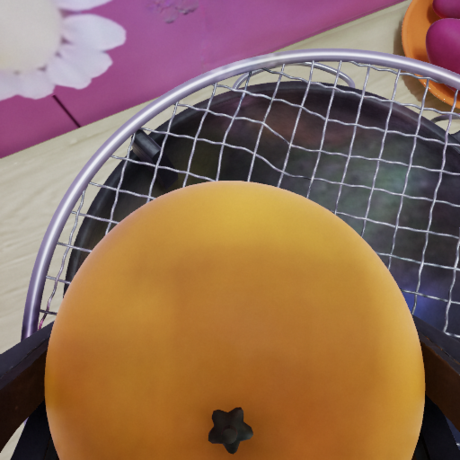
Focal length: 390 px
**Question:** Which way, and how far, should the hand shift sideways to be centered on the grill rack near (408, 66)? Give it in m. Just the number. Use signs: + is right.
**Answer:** +0.082

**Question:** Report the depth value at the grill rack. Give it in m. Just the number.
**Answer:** 0.182

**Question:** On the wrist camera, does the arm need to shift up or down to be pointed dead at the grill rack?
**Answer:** up

